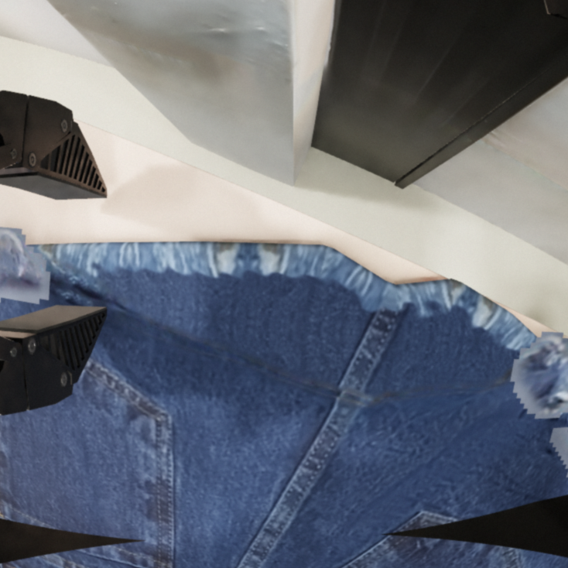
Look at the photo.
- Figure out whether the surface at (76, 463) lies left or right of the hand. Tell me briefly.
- Hmm, left.
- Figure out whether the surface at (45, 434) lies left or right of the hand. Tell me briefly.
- My answer: left.
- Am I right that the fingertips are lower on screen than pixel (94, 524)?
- No.
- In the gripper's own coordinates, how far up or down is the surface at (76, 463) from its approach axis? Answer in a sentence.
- Shift 11.8 cm down.
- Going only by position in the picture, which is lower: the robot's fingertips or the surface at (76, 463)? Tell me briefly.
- In the picture, the surface at (76, 463) appears lower than the robot's fingertips.
